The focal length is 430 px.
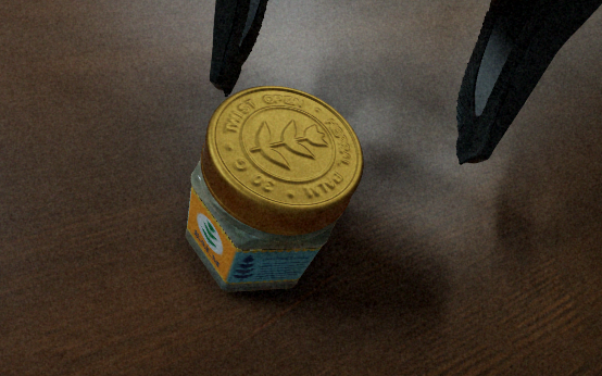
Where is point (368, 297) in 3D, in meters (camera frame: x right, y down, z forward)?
(0.023, 0.037, 0.145)

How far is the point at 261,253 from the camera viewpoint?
0.111 metres

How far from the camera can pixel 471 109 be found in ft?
0.456

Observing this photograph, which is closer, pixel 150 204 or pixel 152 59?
pixel 150 204

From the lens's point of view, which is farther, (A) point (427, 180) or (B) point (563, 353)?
(A) point (427, 180)

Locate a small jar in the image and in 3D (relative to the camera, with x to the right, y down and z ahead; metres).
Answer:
[285,257], at (-0.004, 0.018, 0.115)

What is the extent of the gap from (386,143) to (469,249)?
5.6 centimetres

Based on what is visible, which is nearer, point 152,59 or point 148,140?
point 148,140

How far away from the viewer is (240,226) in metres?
0.102

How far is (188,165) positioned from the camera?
15.4 cm

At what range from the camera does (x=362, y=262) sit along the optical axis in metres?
0.151

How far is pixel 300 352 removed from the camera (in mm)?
128

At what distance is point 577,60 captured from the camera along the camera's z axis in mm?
278

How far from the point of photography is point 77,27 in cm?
17.6

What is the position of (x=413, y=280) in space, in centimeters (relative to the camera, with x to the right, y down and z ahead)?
(4.0, 3.3, 15.3)

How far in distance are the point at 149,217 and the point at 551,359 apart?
5.77 inches

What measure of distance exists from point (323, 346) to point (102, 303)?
6.5cm

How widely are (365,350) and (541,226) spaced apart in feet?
0.342
